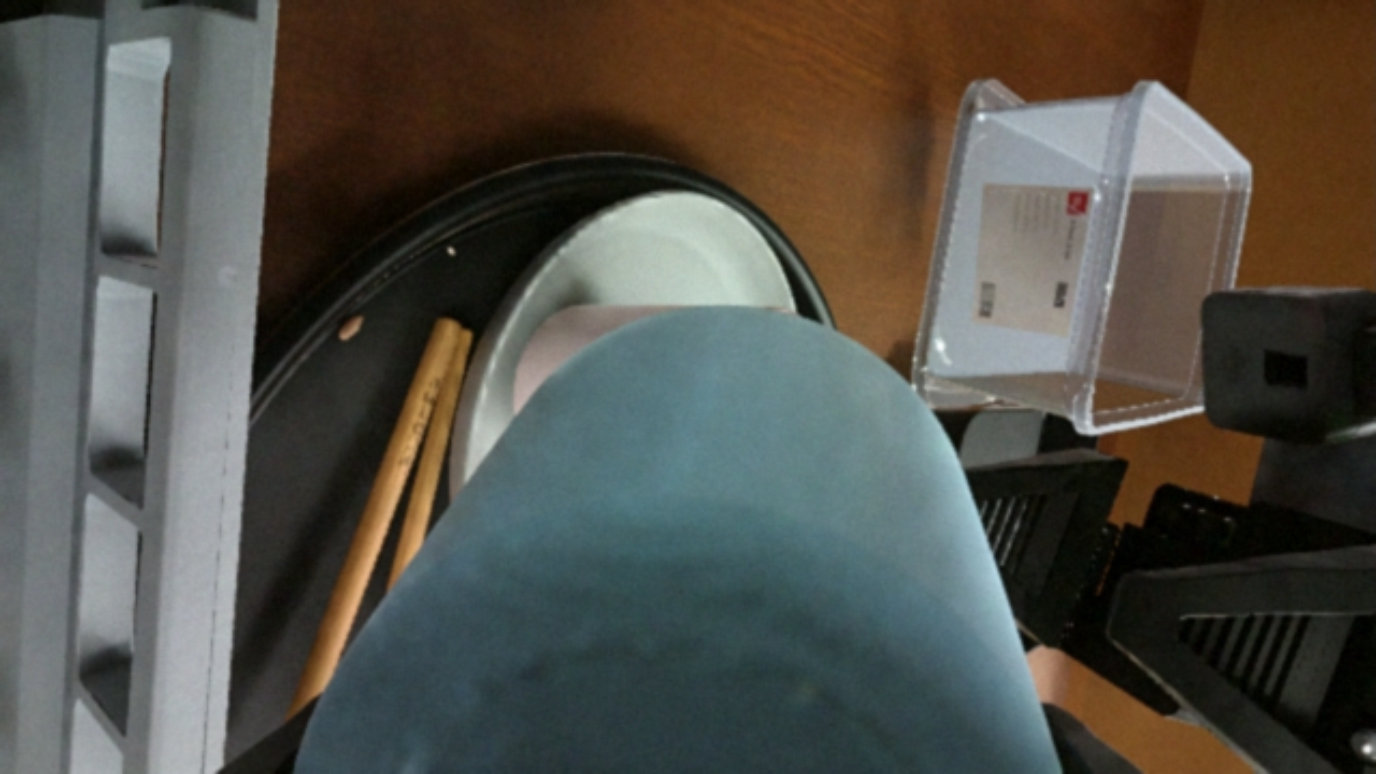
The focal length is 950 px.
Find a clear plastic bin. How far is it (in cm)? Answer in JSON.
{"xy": [1084, 235], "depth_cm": 49.3}
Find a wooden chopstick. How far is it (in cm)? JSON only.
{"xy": [340, 615], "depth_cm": 27.0}
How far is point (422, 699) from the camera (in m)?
0.063
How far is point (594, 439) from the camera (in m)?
0.081
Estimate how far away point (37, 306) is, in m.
0.172
